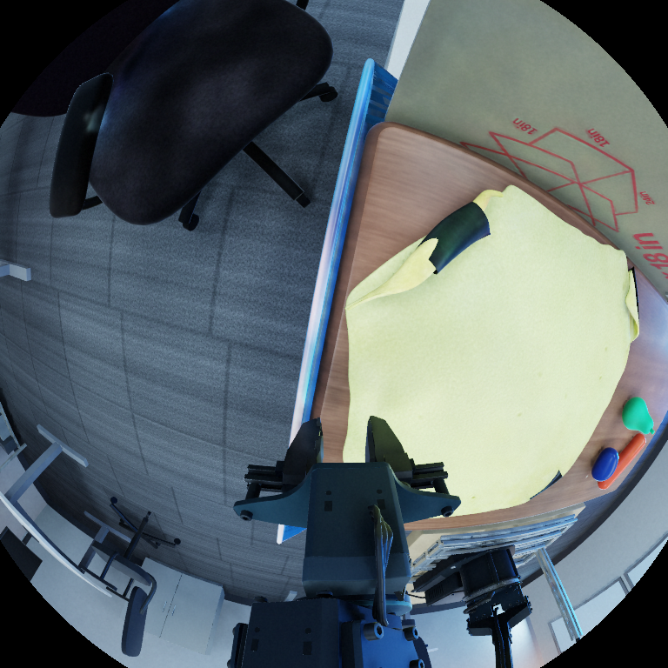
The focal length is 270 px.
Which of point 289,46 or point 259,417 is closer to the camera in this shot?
point 289,46

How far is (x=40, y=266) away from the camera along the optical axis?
0.753m

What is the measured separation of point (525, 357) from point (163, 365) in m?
1.099

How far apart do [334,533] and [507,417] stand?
18.5cm

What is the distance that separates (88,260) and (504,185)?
1304mm

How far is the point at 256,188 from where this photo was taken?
70.3cm

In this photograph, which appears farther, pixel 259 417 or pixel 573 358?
pixel 259 417

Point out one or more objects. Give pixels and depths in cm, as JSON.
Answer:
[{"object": "green toy pear", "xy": [628, 417], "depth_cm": 17.3}, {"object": "yellow cloth", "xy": [507, 352], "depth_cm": 16.3}]

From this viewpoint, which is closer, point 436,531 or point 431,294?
point 431,294

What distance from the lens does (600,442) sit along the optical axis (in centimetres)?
20.8

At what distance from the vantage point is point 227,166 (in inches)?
26.61

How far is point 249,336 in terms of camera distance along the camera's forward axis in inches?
33.83

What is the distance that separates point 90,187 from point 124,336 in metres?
0.653

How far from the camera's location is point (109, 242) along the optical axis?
741 millimetres

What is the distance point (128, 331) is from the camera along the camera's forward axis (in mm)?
862

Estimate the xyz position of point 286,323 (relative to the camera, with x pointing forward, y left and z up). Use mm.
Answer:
(844, 149, 32)

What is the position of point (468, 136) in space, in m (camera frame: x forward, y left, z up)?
(0.117, -0.080, 0.118)

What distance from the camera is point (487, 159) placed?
12.5 cm
